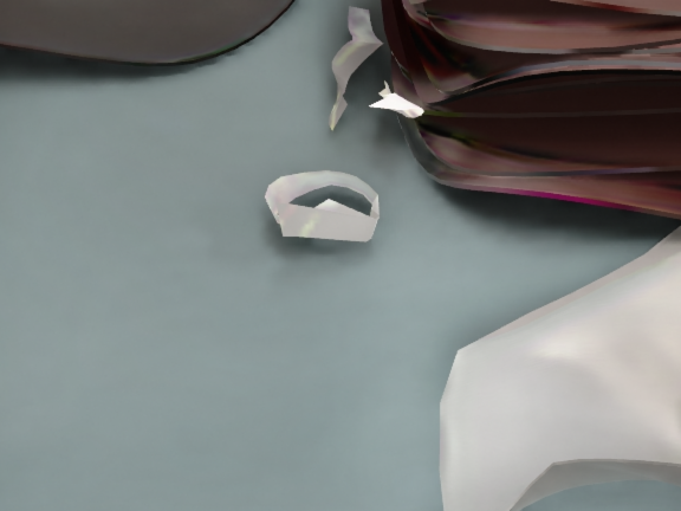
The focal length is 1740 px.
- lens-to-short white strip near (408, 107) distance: 66 cm
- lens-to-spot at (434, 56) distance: 67 cm
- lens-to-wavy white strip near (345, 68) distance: 72 cm
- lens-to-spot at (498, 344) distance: 56 cm
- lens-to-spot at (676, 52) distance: 59 cm
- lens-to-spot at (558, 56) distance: 61 cm
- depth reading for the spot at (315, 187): 65 cm
